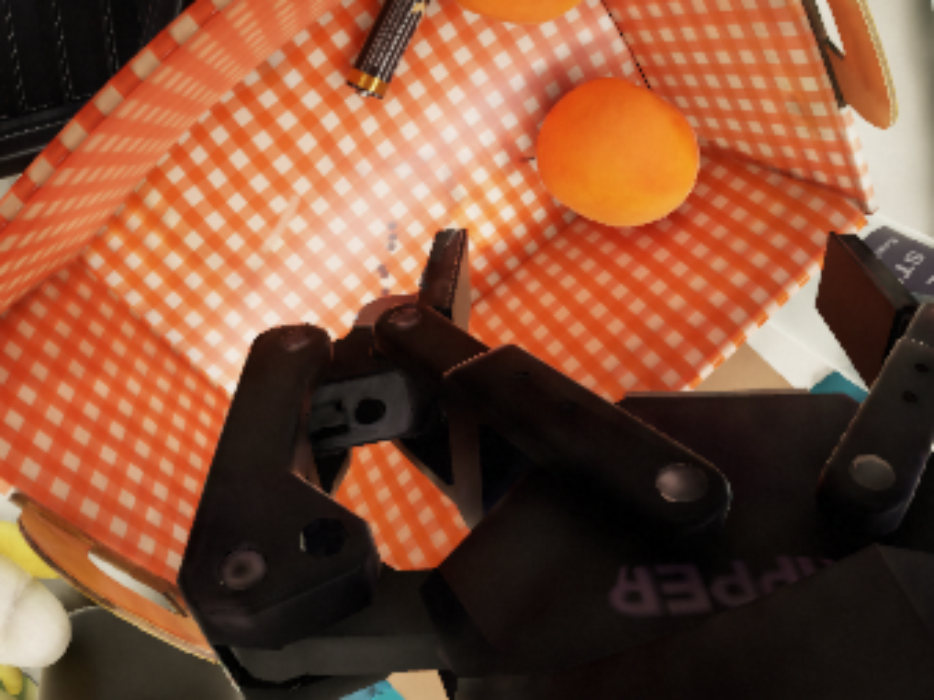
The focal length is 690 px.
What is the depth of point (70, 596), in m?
0.271
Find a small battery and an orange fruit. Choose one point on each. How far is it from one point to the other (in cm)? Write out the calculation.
Small battery: pixel (398, 28), depth: about 20.7 cm
Orange fruit: pixel (637, 175), depth: about 22.3 cm
Offset across the image: about 9.1 cm
Depth offset = 22.3 - 20.7 = 1.6 cm
Total distance = sqrt(offset across the image^2 + depth offset^2) = sqrt(9.1^2 + 1.6^2) = 9.2 cm
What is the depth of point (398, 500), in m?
0.243
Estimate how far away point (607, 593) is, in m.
0.069
